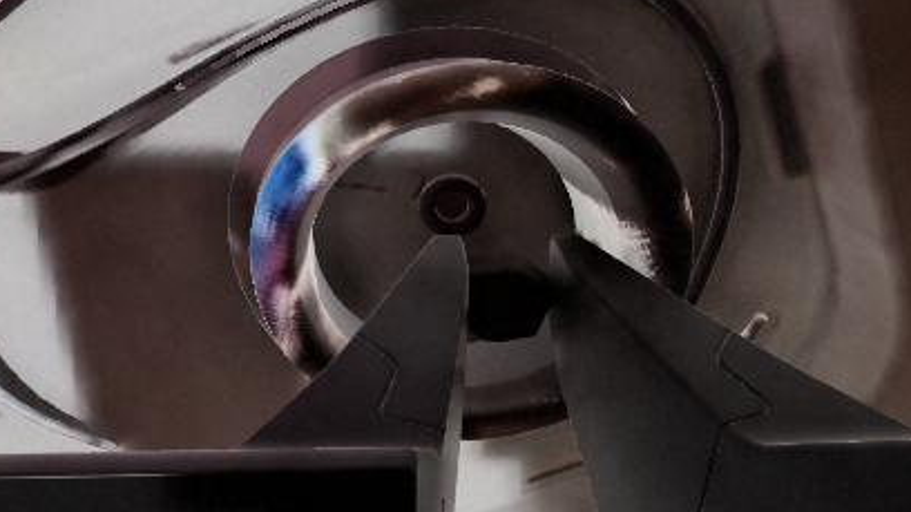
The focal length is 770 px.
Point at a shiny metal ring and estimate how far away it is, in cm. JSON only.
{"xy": [503, 83], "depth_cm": 9.6}
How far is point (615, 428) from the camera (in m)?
0.086
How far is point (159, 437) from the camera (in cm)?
15.6
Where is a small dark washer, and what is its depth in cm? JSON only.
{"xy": [465, 184], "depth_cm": 12.9}
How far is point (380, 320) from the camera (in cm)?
8.1
